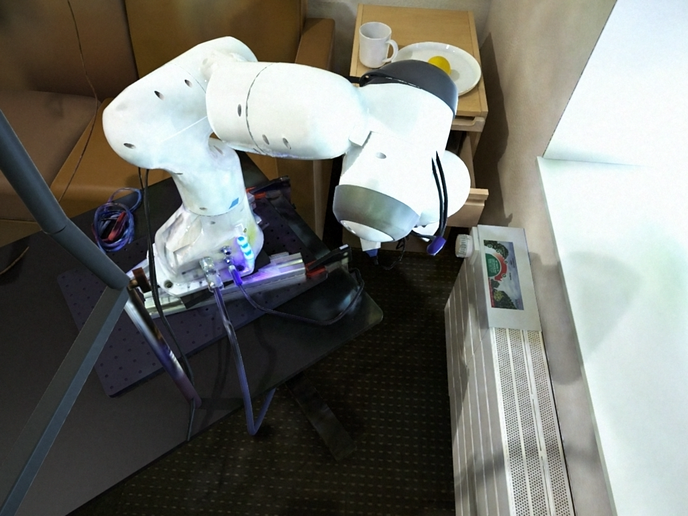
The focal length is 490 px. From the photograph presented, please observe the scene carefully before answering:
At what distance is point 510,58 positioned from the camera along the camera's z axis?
1517 millimetres

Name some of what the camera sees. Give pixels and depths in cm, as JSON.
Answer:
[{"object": "white mug", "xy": [368, 36], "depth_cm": 145.6}, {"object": "dark cord", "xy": [269, 312], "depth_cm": 90.3}]

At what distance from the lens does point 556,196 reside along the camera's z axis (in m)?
1.12

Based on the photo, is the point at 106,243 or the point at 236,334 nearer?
the point at 236,334

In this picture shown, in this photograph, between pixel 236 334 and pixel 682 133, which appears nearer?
pixel 236 334

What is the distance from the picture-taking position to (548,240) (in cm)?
111.3

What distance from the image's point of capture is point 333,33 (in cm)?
169.7

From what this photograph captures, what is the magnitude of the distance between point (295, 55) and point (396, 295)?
0.92 m

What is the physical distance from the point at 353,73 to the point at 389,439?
1121 millimetres

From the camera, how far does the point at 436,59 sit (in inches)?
54.18

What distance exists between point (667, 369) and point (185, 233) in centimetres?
88.4

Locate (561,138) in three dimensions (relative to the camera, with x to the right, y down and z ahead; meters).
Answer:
(0.509, -0.278, 1.143)

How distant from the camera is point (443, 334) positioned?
1.75m

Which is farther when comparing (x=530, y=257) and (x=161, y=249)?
(x=530, y=257)

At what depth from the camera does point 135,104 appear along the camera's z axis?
62.2cm

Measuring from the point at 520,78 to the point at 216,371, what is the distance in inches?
45.66

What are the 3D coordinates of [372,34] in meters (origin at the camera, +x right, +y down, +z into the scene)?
(0.084, -0.663, 1.454)

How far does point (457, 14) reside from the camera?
1659 mm
